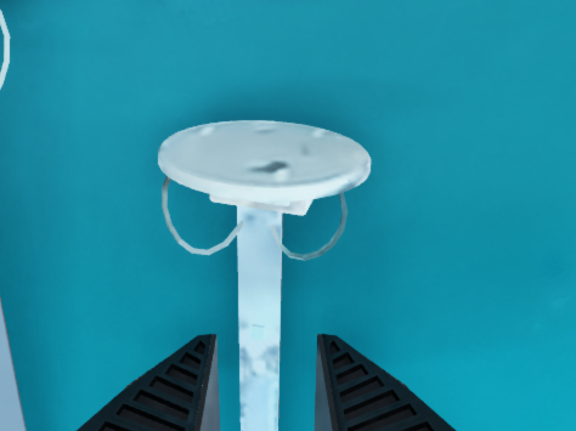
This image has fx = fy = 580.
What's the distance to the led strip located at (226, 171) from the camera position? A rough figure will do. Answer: About 4 inches.
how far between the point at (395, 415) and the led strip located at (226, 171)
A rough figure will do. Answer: About 2 inches.
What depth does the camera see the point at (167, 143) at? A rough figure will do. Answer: About 4 inches.
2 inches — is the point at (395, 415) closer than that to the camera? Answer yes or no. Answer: No.
